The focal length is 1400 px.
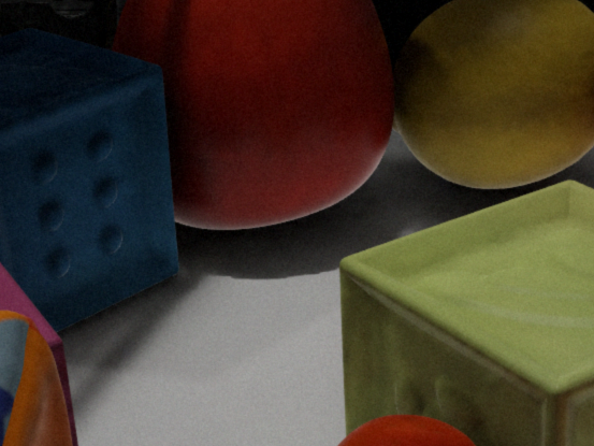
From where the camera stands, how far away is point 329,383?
30.4 cm

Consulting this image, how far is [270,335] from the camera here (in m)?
0.324

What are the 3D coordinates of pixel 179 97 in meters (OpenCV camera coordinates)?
(-0.028, -0.030, 0.339)

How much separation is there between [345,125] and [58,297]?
0.082m

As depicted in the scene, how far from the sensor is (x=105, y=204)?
0.330m

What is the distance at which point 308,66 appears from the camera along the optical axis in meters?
0.337

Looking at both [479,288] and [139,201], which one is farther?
[139,201]

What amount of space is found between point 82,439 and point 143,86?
8.7 cm

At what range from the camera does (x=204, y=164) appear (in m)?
0.343

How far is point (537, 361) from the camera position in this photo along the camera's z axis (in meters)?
0.213

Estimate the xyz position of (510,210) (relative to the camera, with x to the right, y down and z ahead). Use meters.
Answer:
(0.039, -0.002, 0.255)

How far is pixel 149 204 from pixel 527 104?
9.8cm

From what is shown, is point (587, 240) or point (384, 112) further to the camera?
point (384, 112)

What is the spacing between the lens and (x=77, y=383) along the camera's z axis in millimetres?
309

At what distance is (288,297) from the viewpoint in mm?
340

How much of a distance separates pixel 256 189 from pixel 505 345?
14.0 cm

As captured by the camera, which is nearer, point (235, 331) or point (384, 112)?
point (235, 331)
